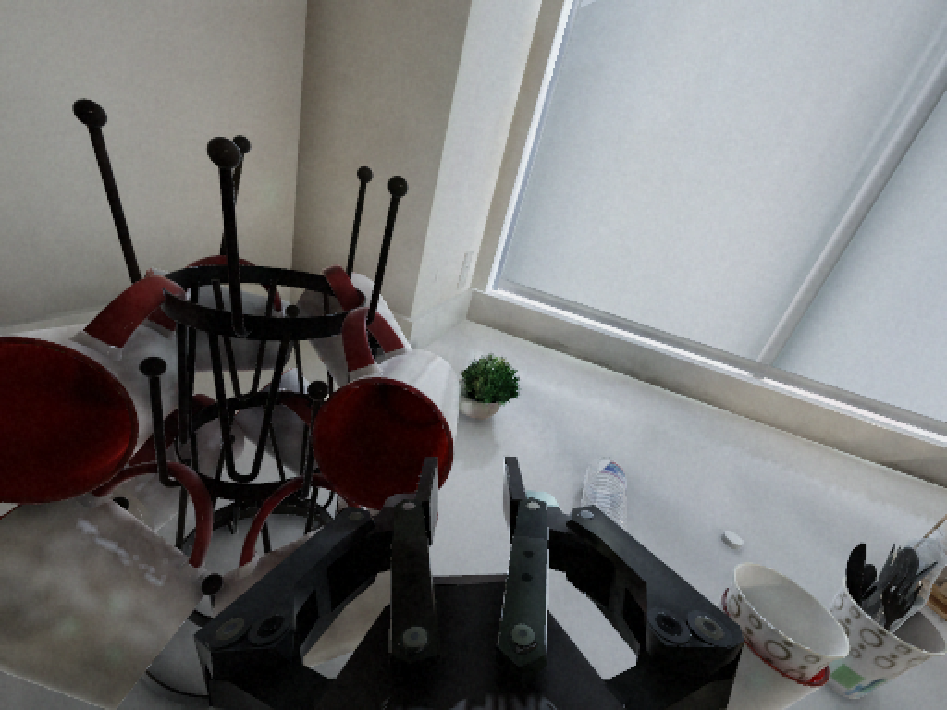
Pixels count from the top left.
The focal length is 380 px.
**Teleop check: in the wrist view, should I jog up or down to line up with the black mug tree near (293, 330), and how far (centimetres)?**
6 cm up

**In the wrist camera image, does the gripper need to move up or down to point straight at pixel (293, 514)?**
down

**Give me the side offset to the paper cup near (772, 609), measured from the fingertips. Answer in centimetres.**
31 cm right

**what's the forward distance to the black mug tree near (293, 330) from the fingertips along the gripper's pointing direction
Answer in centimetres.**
~6 cm

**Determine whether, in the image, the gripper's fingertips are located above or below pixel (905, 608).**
above

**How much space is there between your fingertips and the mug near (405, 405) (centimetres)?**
~16 cm

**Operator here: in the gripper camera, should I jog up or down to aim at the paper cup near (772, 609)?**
down

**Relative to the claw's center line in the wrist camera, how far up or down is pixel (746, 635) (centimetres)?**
23 cm down

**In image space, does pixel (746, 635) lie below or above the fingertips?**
below

